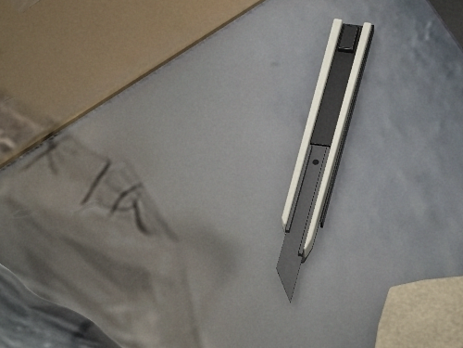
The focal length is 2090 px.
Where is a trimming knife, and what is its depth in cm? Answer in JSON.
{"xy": [324, 132], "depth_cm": 98.0}
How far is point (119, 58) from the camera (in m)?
1.019
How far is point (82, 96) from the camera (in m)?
1.004
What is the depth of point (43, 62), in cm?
101.9
